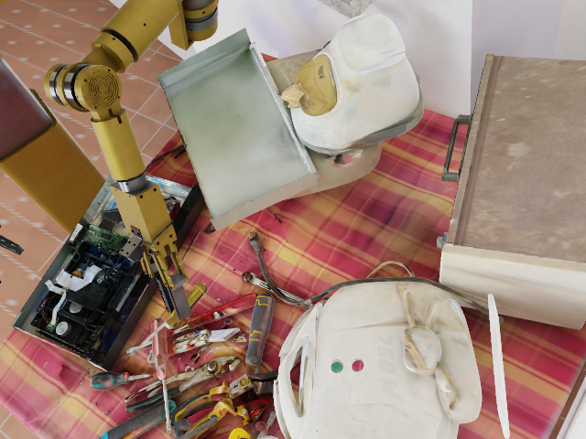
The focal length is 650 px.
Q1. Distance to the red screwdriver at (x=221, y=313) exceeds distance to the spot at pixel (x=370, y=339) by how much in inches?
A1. It's 8.0 in farther away.

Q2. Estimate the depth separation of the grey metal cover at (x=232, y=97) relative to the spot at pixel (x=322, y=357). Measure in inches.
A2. Roughly 11.8 in farther from the camera.

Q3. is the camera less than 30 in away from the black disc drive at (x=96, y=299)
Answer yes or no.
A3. no

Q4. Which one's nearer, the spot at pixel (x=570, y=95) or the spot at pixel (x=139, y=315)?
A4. The spot at pixel (x=570, y=95) is closer.

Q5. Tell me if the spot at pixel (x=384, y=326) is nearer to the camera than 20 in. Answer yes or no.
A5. no

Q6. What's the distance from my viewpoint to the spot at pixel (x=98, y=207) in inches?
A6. 51.3 in from the camera.

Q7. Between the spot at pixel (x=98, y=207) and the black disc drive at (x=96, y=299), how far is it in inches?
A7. roughly 9.1 in

